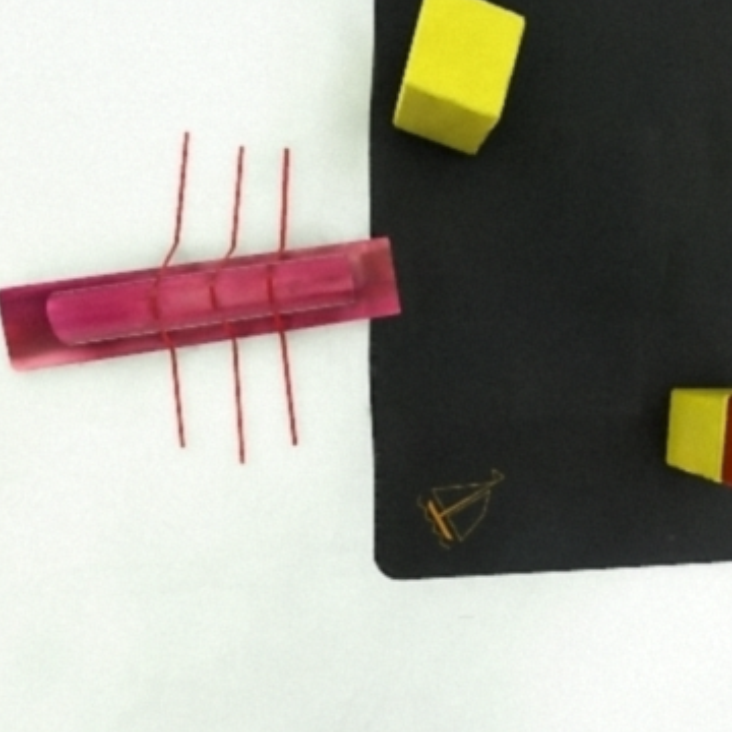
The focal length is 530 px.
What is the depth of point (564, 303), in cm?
32.5
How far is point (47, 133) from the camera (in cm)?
27.3
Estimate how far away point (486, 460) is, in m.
0.329
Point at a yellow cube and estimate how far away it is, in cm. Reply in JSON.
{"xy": [442, 70], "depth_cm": 24.9}
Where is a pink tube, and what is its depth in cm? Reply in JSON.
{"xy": [147, 301], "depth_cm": 26.3}
